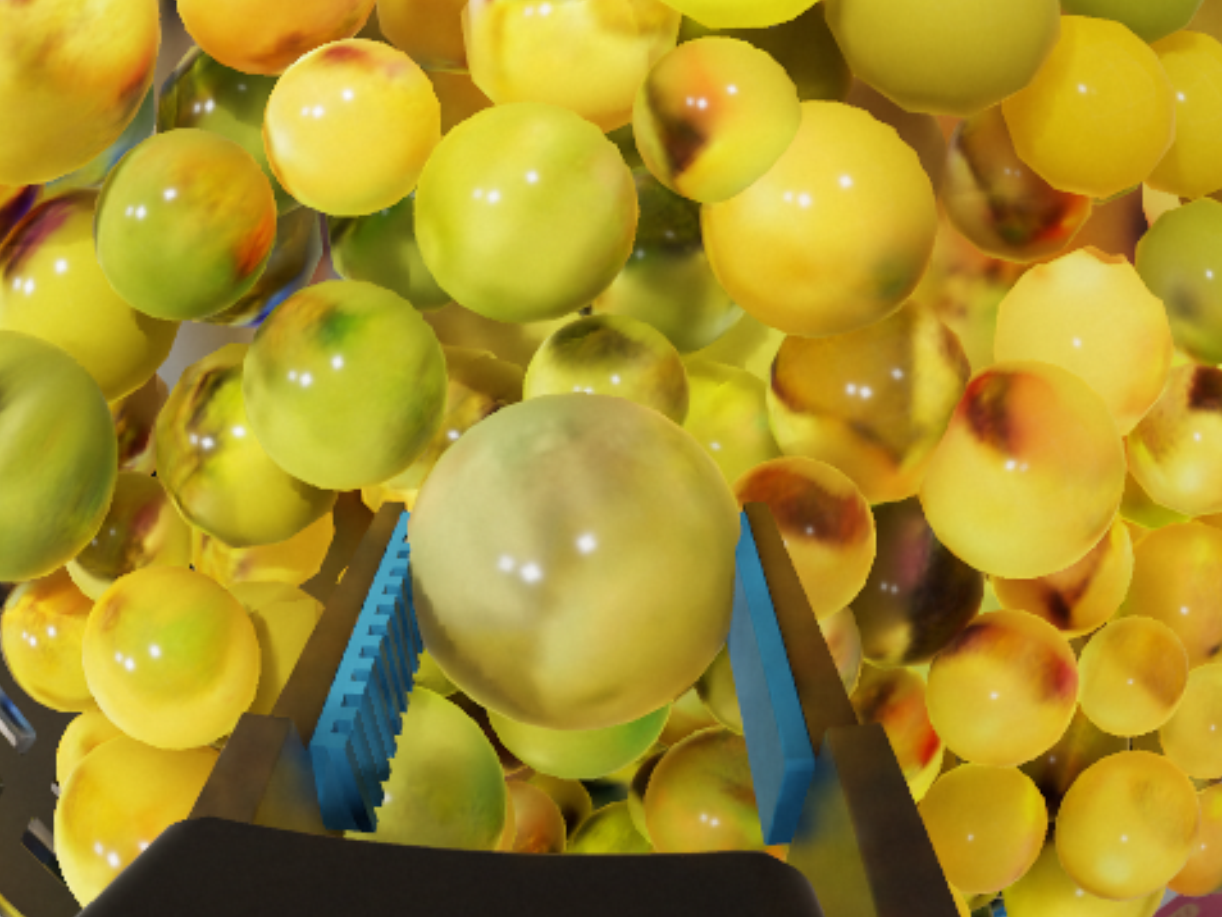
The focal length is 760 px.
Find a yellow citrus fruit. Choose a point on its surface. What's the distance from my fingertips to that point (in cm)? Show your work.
Where the fingertips would meet: at (573, 552), depth ≈ 11.6 cm
Yellow citrus fruit: at (582, 585), depth ≈ 8.9 cm
Forward = object depth - fingertip depth = 8.9 - 11.6 = -2.7 cm
Right of the fingertips ≈ 0.2 cm
Down from the fingertips ≈ -0.1 cm
Straight-line distance = sqrt(forward^2 + right^2 + down^2) = sqrt((-2.7)^2 + 0.2^2 + (-0.1)^2) = 2.7 cm
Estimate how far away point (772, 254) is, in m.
0.152
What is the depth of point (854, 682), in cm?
18.5
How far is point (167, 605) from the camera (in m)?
0.135
